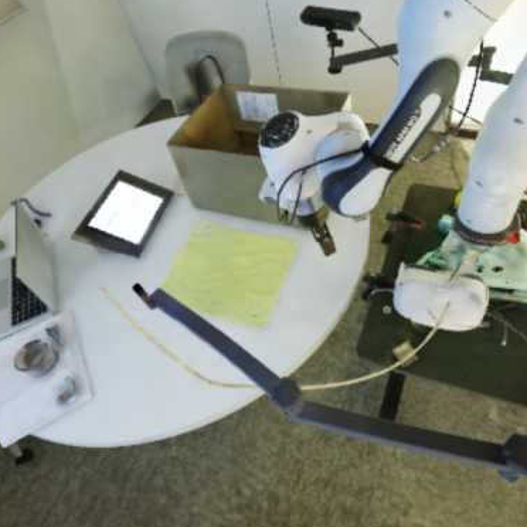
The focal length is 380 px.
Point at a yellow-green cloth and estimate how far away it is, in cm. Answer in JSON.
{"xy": [223, 275], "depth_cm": 113.2}
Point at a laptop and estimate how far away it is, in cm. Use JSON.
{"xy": [3, 301], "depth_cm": 116.6}
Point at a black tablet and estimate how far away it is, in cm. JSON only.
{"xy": [129, 231], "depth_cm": 123.7}
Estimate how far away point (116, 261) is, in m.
1.226
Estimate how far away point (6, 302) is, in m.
1.161
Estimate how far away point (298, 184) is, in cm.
63.7
